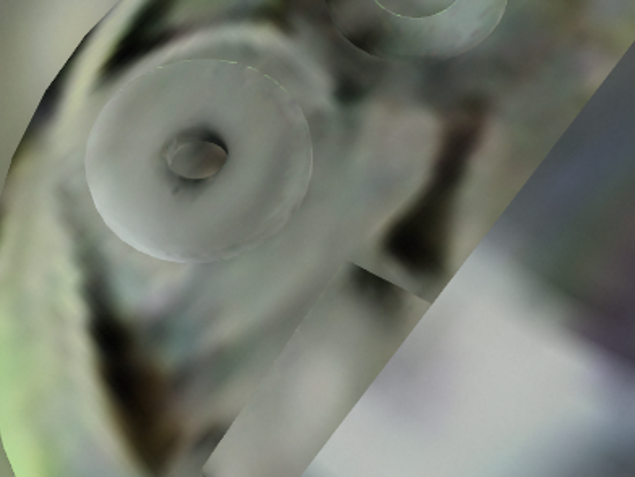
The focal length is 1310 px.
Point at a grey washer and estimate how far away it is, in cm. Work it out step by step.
Location: (243, 184)
Opposite edges: (84, 160), (312, 160)
Size in the image = 312 - 84 = 228 px
Physical size ≈ 5.2 cm
Distance = focal length * physical size / size in the image = 1310 * 5.2 / 228 = 29.9 cm
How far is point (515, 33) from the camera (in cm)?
31.1
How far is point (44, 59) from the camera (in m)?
0.311
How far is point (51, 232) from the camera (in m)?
0.300
